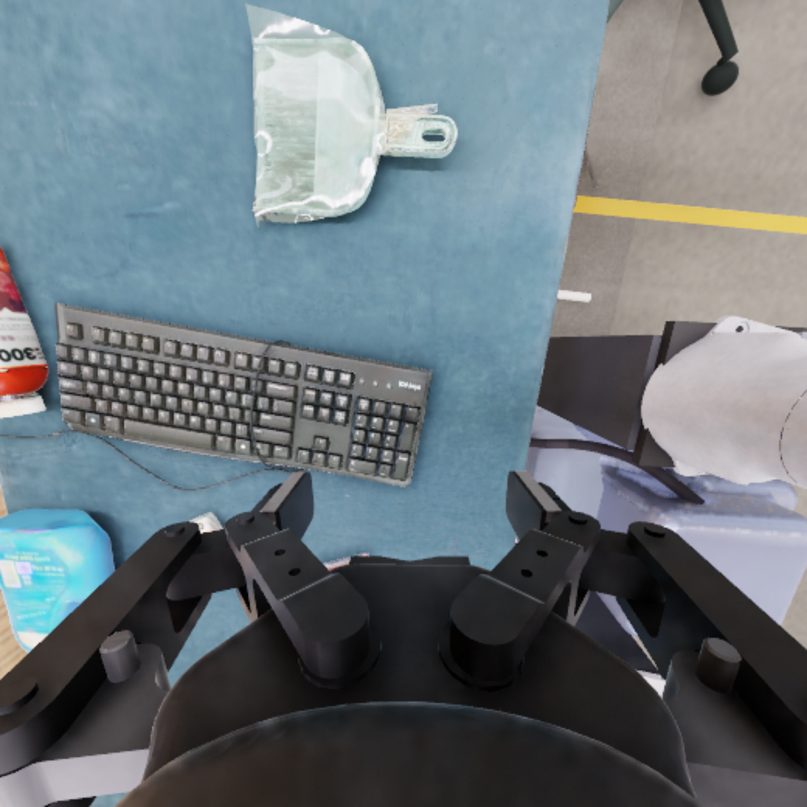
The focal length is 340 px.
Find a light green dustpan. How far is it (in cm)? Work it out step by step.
Location: (326, 107)
Edge pixels: (254, 114), (437, 107)
Span in pixels = sqrt((437 - 254)^2 + (114 - 107)^2) = 183 px
Actual span: about 17.7 cm
Depth = focal length * actual span / span in pixels = 340 * 17.7 / 183 = 32.9 cm
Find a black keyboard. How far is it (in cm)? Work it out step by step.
Location: (169, 398)
Edge pixels: (57, 366), (251, 401)
Span in pixels = sqrt((251 - 57)^2 + (401 - 366)^2) = 197 px
Actual span: about 22.9 cm
Depth = focal length * actual span / span in pixels = 340 * 22.9 / 197 = 39.5 cm
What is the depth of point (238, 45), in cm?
33.2
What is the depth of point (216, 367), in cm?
39.7
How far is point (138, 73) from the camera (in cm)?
34.0
